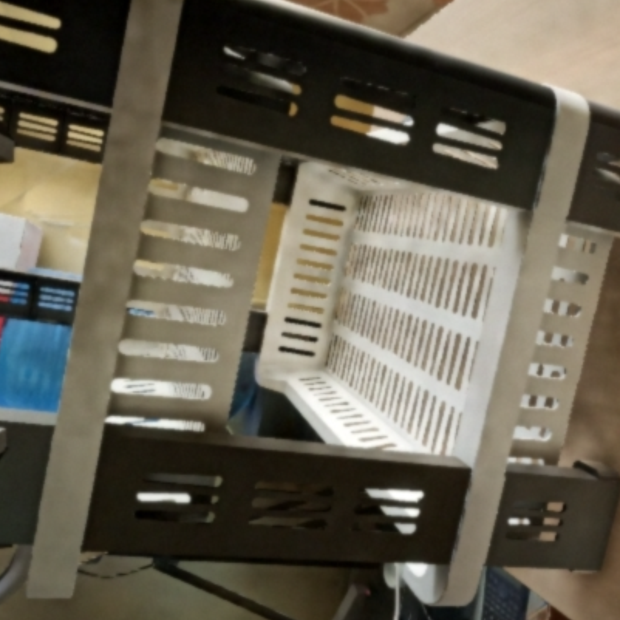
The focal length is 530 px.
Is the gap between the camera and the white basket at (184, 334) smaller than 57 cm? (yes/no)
yes
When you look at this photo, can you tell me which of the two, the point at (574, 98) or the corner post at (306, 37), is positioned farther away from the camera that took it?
I'd go with the point at (574, 98).
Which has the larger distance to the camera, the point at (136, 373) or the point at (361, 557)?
The point at (361, 557) is the farther one.
